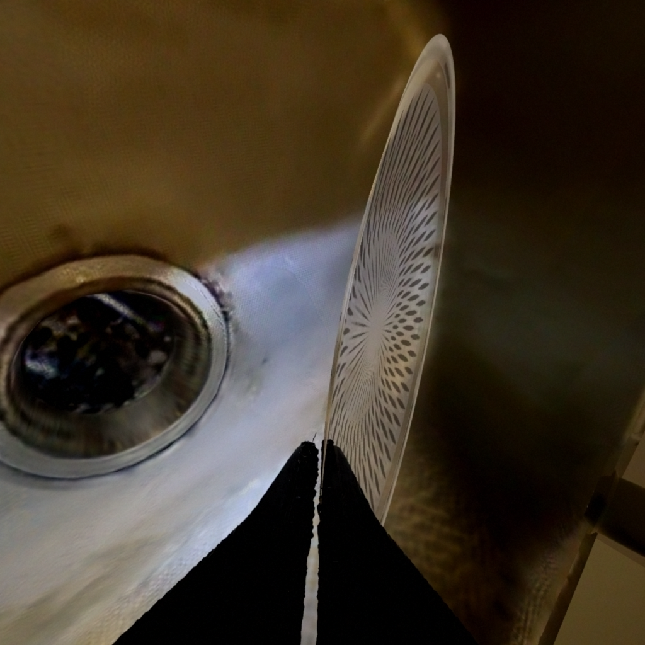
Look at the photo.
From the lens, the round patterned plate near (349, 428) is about 7 inches away.
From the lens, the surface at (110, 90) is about 5 inches away.
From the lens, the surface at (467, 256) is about 12 inches away.
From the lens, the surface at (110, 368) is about 8 inches away.
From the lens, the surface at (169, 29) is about 5 inches away.
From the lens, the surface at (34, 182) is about 5 inches away.
